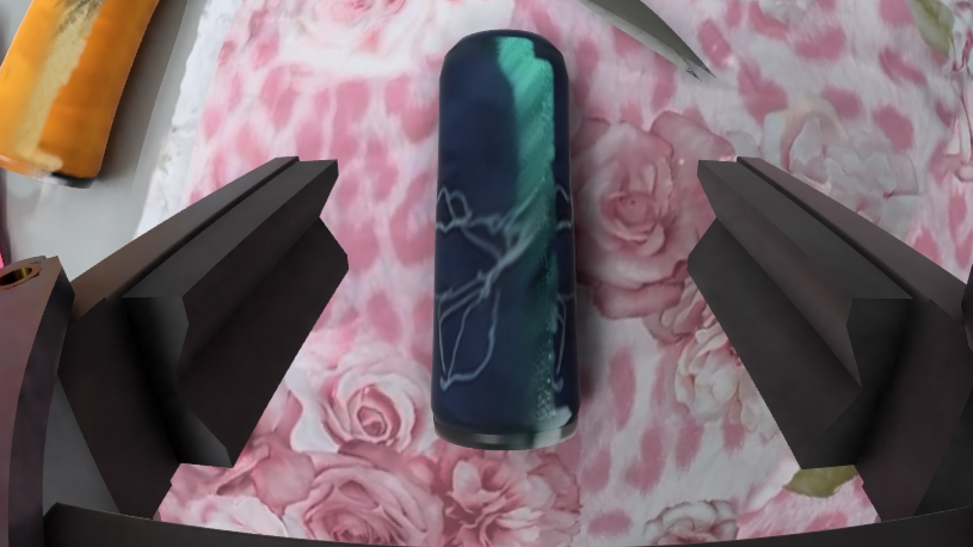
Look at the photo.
The dark navy cylinder @ column 506, row 254 within 70mm of the fingers' ends? Answer: yes
Within 40mm, is the end effector aimed at the spot at pixel column 480, row 91? Answer: yes
How deep is the spot at pixel column 480, row 91 relative to the fingertips, in the gripper's pointing direction? Answer: 40mm
